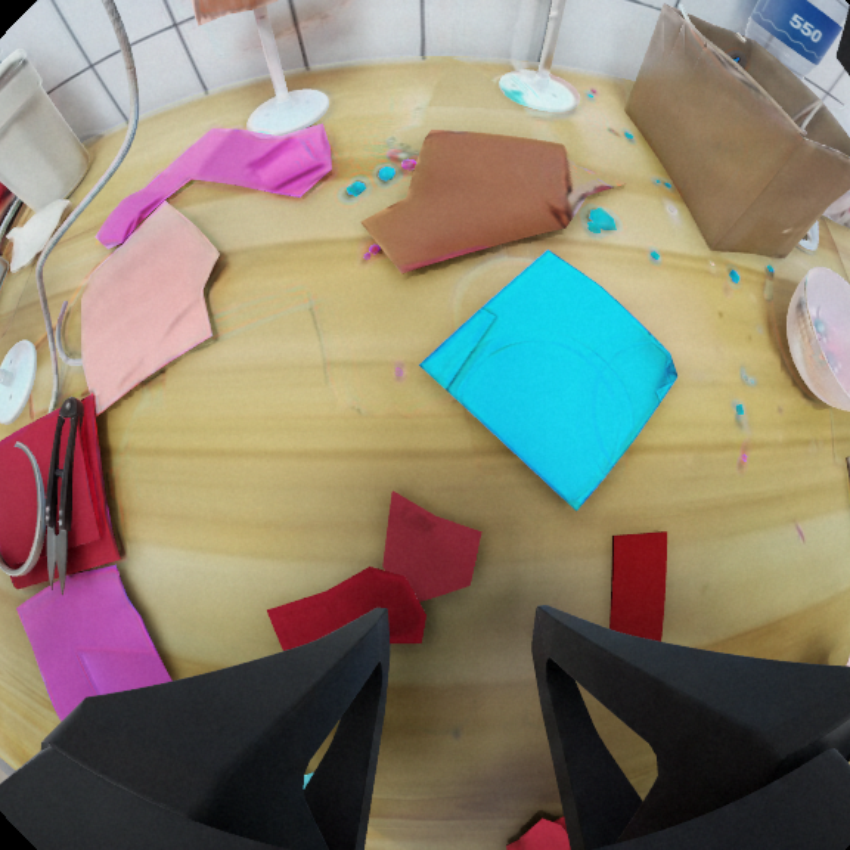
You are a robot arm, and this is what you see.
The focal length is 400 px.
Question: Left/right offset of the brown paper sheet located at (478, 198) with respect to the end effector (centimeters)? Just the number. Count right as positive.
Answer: 1.5

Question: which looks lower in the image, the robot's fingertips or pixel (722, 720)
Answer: pixel (722, 720)

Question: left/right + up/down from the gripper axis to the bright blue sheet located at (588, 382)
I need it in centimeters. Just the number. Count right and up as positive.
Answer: (6.0, 6.0)

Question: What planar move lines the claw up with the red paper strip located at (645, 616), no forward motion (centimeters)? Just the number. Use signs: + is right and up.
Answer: (8.6, -4.1)

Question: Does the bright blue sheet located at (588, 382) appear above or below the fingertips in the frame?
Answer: above

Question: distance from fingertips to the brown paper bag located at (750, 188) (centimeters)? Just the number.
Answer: 24.9

